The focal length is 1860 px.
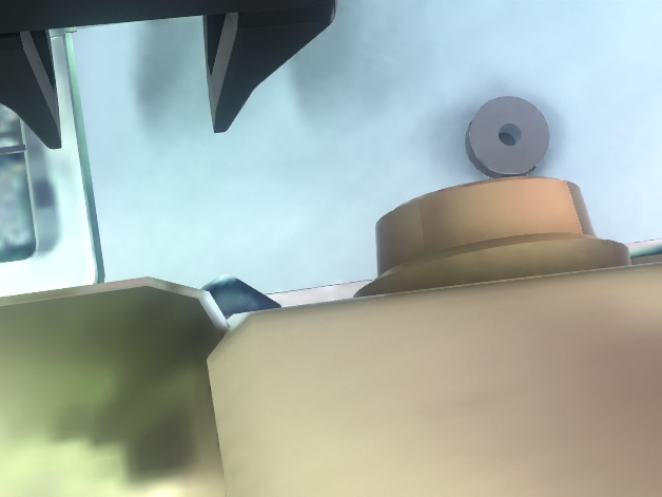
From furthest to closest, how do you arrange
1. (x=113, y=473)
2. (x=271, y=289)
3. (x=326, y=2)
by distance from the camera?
(x=271, y=289), (x=326, y=2), (x=113, y=473)

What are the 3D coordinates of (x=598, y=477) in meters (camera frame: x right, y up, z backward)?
(0.032, -0.027, -0.221)

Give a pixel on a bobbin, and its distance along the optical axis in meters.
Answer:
(532, 137), 0.474 meters

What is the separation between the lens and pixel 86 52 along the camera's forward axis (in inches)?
18.83

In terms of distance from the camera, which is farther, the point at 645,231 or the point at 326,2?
the point at 645,231

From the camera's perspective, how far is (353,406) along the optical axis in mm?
222

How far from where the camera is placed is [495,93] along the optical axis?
1.595ft

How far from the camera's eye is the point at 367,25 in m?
0.487

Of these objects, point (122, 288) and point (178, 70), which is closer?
point (122, 288)

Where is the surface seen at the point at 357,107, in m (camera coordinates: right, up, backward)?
(0.007, 0.037, -0.482)

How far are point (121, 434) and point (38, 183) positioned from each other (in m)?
0.250

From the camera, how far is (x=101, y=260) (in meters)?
0.466

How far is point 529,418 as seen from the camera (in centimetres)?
22.3

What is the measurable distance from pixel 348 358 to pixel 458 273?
2.9cm

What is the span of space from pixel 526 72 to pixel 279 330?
0.903 feet

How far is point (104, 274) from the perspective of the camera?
46.5 centimetres

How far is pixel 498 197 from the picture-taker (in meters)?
0.253
